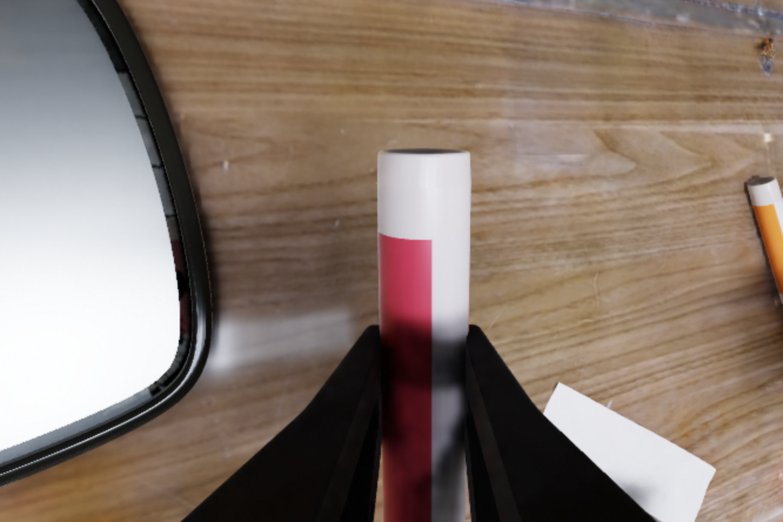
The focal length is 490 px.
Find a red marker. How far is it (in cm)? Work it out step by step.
Pixel: (426, 512)
Edges: (381, 377), (465, 377)
Apparent size = 465 - 381 = 84 px
True size ≈ 1.7 cm
Depth = focal length × true size / apparent size = 490 × 1.7 / 84 = 9.9 cm
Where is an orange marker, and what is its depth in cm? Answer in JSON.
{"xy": [774, 226], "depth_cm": 34.3}
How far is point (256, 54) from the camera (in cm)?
21.1
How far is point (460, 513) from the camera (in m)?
0.103
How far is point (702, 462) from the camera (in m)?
0.322
